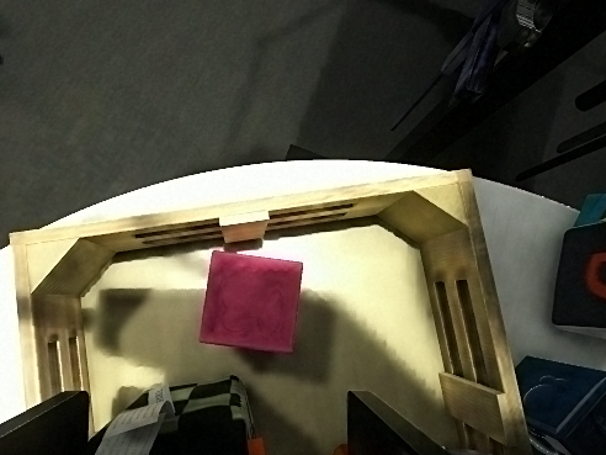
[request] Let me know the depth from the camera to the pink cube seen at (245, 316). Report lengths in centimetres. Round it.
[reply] Around 15 cm.
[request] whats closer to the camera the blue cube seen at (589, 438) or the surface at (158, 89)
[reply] The blue cube seen at (589, 438).
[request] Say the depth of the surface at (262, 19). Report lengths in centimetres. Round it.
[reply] Around 119 cm.
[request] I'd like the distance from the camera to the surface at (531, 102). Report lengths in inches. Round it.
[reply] Around 53 in.
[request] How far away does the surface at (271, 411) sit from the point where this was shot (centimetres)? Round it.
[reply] Around 18 cm.
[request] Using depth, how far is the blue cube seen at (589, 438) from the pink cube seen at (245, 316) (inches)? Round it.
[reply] Around 8 in.
